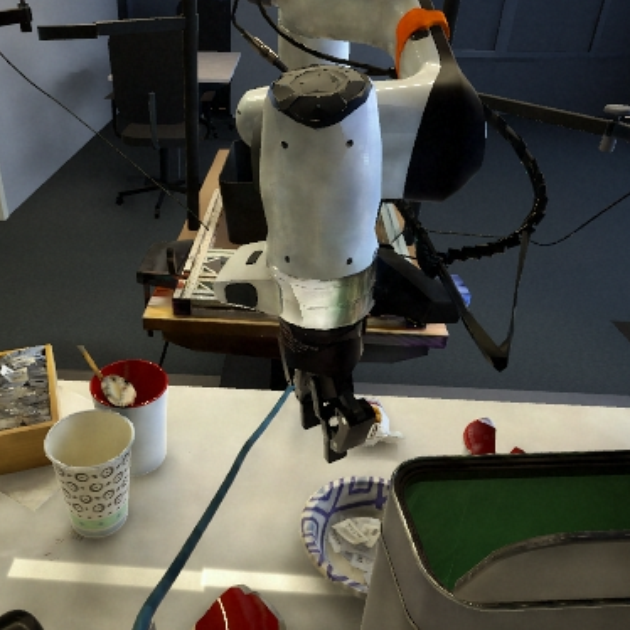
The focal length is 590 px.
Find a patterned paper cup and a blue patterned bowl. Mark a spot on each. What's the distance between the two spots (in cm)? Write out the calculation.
Patterned paper cup: at (78, 459), depth ≈ 64.9 cm
Blue patterned bowl: at (346, 501), depth ≈ 65.0 cm
Gap across the image ≈ 29.7 cm
Depth gap = 65.0 - 64.9 = 0.1 cm
Straight-line distance = √(gap across the image² + depth gap²) = √(29.7² + 0.1²) = 29.7 cm
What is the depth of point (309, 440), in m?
0.759
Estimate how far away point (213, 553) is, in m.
0.614
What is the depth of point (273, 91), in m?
0.398
